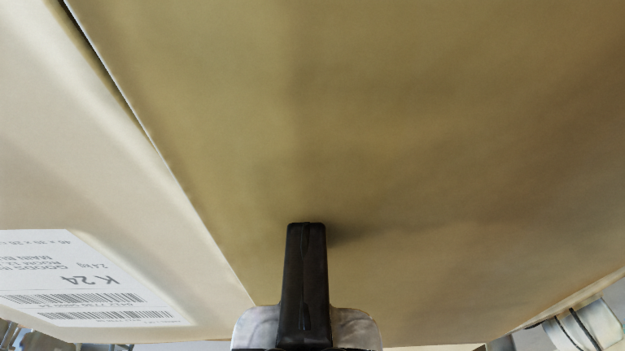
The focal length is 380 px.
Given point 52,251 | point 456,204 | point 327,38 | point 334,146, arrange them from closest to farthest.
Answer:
point 327,38 → point 334,146 → point 456,204 → point 52,251

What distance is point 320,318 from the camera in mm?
92

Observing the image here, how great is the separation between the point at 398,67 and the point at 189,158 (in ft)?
0.16

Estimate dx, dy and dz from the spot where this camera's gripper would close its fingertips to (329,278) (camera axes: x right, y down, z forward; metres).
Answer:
(0.009, 0.022, 0.033)

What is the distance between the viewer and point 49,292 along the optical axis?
202 mm

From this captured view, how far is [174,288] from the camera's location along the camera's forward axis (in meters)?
0.19

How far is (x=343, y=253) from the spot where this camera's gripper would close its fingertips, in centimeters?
2.0

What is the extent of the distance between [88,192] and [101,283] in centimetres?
10.0

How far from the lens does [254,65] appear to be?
6.7 centimetres

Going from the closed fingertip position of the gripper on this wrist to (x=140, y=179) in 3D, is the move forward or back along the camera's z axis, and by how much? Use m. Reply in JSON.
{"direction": "back", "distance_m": 0.018}

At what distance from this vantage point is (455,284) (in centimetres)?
17.4

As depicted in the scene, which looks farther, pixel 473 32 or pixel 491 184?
pixel 491 184

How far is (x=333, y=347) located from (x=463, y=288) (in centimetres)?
11.3

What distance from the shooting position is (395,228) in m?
0.12

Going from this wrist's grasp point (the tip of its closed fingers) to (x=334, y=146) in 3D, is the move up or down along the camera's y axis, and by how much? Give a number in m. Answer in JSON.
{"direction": "up", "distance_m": 0.027}

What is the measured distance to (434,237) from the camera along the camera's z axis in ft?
0.42

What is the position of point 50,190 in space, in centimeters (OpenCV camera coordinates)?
(-7.8, 0.4, 11.2)

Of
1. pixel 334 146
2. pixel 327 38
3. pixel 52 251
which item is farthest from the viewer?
pixel 52 251

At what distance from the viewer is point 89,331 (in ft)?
0.90

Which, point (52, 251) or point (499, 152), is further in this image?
point (52, 251)

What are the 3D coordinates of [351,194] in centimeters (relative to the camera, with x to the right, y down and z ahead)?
(1.0, 0.5, 10.2)

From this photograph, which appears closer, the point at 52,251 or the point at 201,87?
the point at 201,87

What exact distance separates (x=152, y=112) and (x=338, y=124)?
1.47 inches

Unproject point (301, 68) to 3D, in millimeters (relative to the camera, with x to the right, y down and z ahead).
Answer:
(-2, -19, 68)

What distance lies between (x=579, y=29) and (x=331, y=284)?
0.13m

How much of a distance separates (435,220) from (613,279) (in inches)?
5.10

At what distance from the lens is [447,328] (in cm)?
25.8
